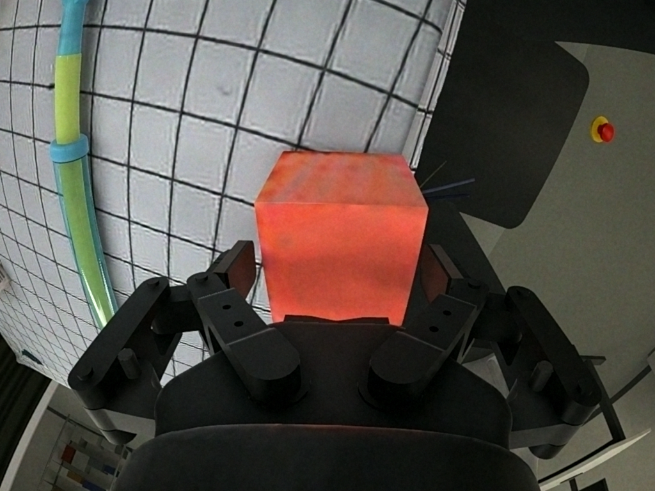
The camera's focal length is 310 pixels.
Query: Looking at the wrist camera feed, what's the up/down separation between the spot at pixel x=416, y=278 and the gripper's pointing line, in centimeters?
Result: 10.9 cm down
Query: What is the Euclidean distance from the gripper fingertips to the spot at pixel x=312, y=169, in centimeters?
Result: 4.5 cm
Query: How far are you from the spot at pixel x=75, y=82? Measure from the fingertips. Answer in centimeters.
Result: 20.2 cm
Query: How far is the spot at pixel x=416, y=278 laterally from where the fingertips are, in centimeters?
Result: 9.2 cm to the right
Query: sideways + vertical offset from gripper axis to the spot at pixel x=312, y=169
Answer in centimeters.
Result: 1.3 cm to the left, then 4.2 cm up
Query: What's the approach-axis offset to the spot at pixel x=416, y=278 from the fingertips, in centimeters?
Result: 17.6 cm
